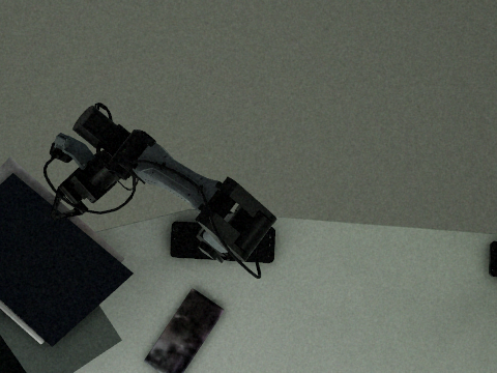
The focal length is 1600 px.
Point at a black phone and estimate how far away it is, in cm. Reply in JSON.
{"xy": [179, 343], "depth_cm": 304.9}
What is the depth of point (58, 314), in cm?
290.7
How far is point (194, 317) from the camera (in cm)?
305.5
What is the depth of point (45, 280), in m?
2.91
